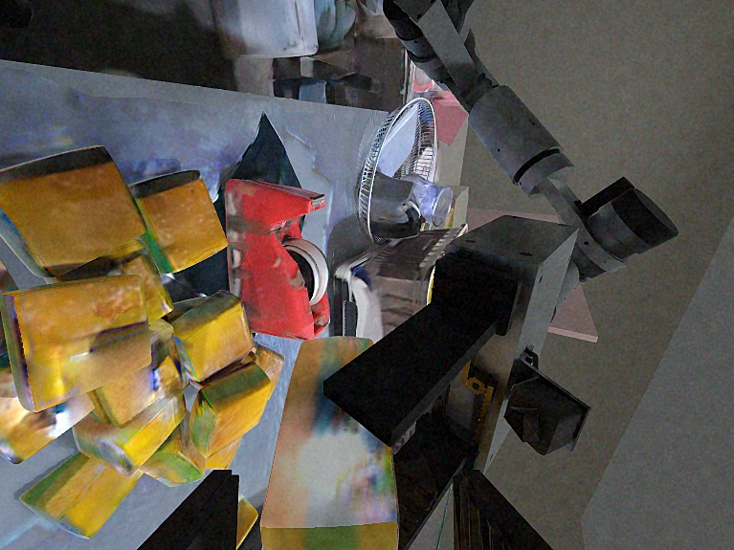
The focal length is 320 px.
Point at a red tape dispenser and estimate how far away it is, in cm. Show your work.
Pixel: (276, 297)
Opposite edges: (274, 183), (280, 337)
Size in the image = sqrt((280 - 274)^2 + (337 - 183)^2) = 154 px
Physical size: about 19.3 cm
Depth = focal length * physical size / size in the image = 320 * 19.3 / 154 = 40.1 cm
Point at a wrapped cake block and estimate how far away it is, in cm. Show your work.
Pixel: (113, 332)
Opposite edges: (68, 281), (88, 391)
Size in the image = sqrt((88 - 68)^2 + (391 - 281)^2) = 112 px
Physical size: about 7.9 cm
Depth = focal length * physical size / size in the image = 320 * 7.9 / 112 = 22.6 cm
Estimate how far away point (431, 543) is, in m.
0.58
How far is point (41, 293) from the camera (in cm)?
20.1
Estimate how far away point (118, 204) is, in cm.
25.0
